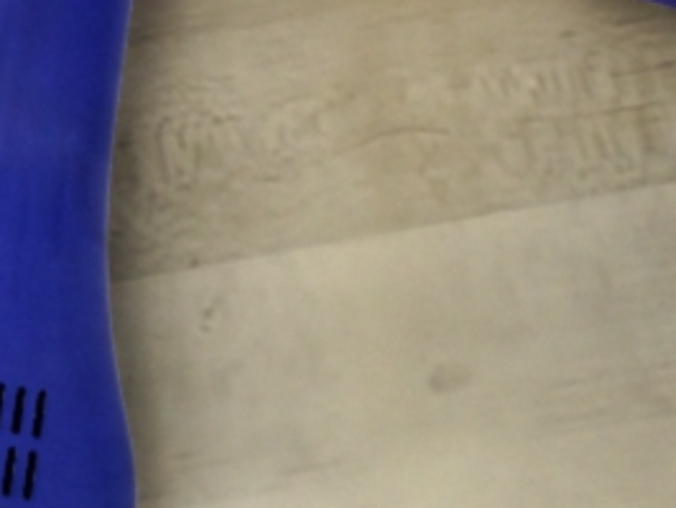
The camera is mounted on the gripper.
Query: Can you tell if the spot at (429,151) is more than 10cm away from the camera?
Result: Yes
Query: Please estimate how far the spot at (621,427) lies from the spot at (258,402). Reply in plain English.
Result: The segment joining the spot at (621,427) and the spot at (258,402) has a length of 6.9cm.
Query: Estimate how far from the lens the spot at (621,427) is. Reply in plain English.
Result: The spot at (621,427) is at a depth of 25.8cm.
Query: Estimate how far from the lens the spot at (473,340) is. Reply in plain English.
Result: The spot at (473,340) has a depth from the camera of 26.1cm.
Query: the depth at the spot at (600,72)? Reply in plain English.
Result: The distance between the camera and the spot at (600,72) comes out to 28.4cm.
